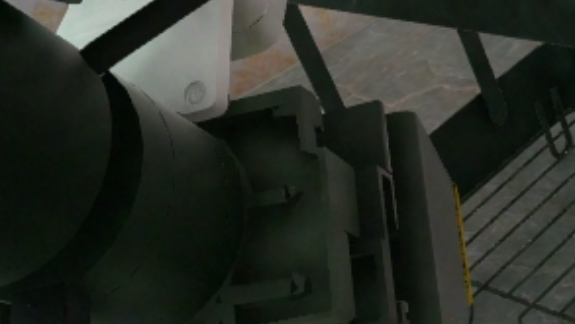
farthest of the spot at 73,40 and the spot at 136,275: The spot at 73,40.
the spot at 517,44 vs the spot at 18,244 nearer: The spot at 18,244.
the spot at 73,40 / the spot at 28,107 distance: 11 centimeters.
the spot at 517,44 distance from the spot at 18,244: 70 centimeters.
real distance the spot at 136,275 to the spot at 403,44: 72 centimeters.
